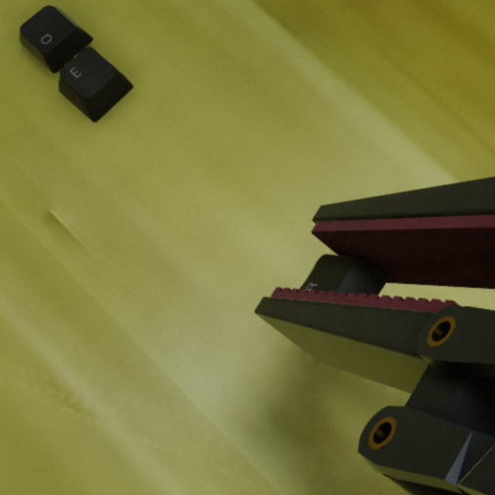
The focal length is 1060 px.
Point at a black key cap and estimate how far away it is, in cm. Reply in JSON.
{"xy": [108, 84], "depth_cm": 33.4}
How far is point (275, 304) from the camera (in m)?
0.241
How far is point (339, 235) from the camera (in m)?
0.243
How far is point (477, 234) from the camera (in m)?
0.198
